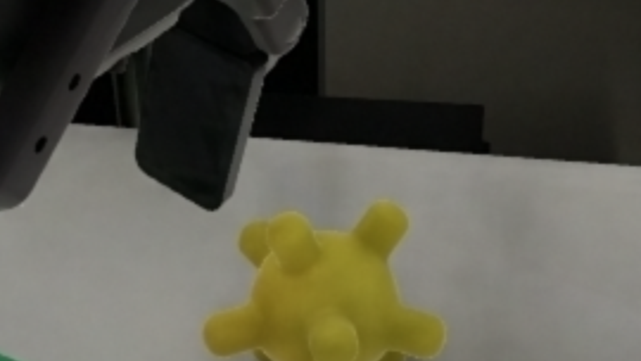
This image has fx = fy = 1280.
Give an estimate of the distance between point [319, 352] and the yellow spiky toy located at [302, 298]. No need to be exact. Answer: 0.02 meters
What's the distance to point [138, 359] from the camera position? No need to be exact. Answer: Maybe 0.45 meters.
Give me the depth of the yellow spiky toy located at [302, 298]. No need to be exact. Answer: Approximately 0.40 meters.
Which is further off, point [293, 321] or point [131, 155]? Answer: Point [131, 155] is further away.
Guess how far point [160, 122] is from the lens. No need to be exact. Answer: Roughly 0.25 meters.
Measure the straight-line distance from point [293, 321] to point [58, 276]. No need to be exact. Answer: It's about 0.13 meters.
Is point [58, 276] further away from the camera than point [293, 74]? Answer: no
